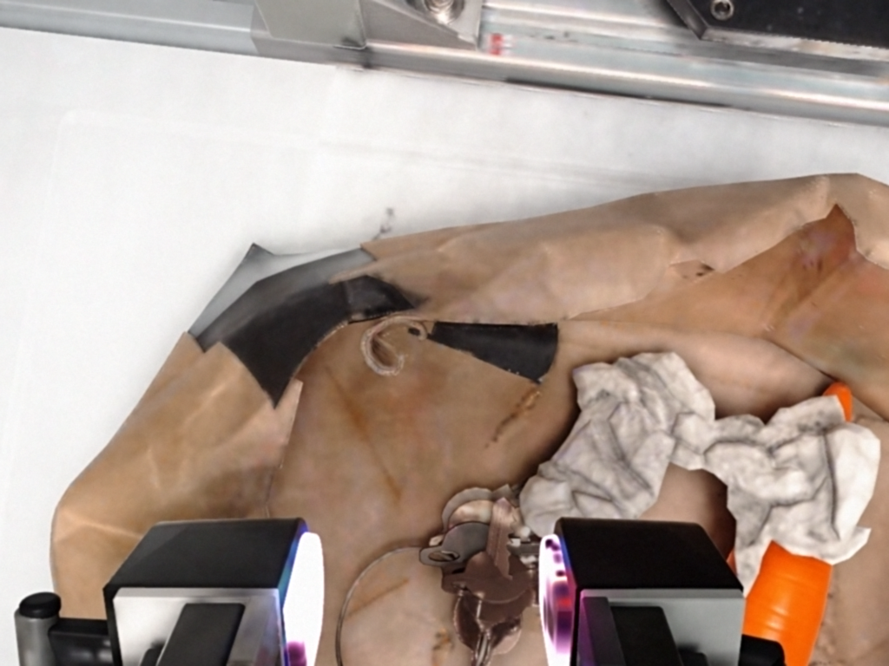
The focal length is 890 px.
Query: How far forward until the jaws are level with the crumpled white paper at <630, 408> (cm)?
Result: Approximately 9.4 cm.
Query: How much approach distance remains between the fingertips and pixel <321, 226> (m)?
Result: Around 0.137 m forward.
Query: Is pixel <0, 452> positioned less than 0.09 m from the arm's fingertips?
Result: No
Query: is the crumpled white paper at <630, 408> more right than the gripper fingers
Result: Yes
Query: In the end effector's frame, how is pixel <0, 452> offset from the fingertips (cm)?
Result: Go 13.7 cm left, 3.2 cm down and 10.4 cm forward.
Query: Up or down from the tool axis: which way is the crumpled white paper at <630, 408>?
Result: It's down.
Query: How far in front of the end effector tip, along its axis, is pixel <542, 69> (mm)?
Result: 144 mm in the pointing direction.
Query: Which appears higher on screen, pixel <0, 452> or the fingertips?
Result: Pixel <0, 452> is higher in the shot.
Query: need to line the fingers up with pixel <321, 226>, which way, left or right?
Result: Should be left.
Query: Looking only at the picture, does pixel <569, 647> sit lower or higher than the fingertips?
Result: Pixel <569, 647> is lower in the picture.
